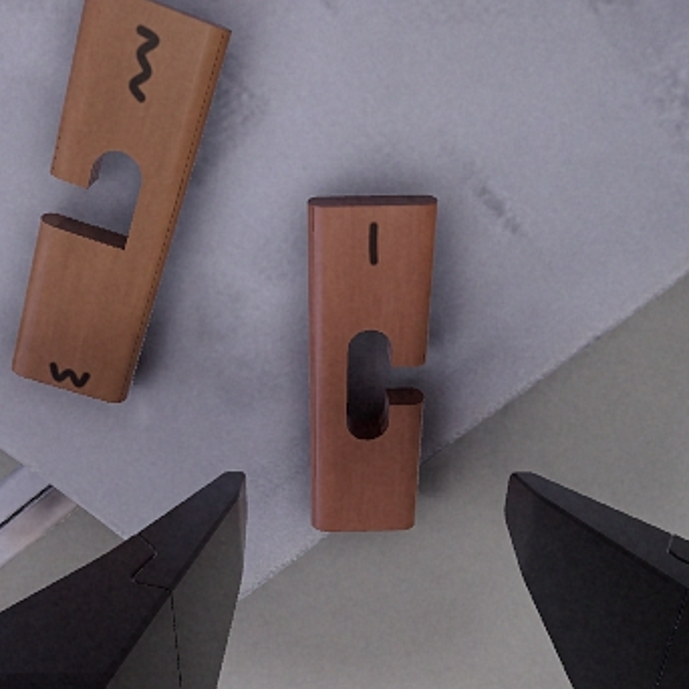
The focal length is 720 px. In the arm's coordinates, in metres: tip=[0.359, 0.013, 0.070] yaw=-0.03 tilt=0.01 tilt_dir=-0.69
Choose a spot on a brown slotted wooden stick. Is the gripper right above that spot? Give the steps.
Brown slotted wooden stick: pixel (355, 484)
Going straight down, the gripper lands at: (356, 368)
Gap right in the image: about 0.000 m
Gap up in the image: about -0.029 m
Image right, in the arm's axes = (cos(yaw), sin(yaw)) = (cos(-0.03), sin(-0.03)) = (1.000, -0.030)
Image up, in the arm's axes = (-sin(yaw), cos(yaw)) = (0.030, 1.000)
Move = gap right * image right + gap up * image up = 0.000 * (1.000, -0.030) + (-0.029) * (0.030, 1.000) = (-0.001, -0.029) m
Goal = tip + move = (0.359, 0.013) + (-0.001, -0.029) = (0.358, -0.016) m
Distance to move = sqrt((-0.001)^2 + (-0.029)^2) = 0.029 m
Lined up (within 0.02 m)? 0.029 >= 0.02, so no
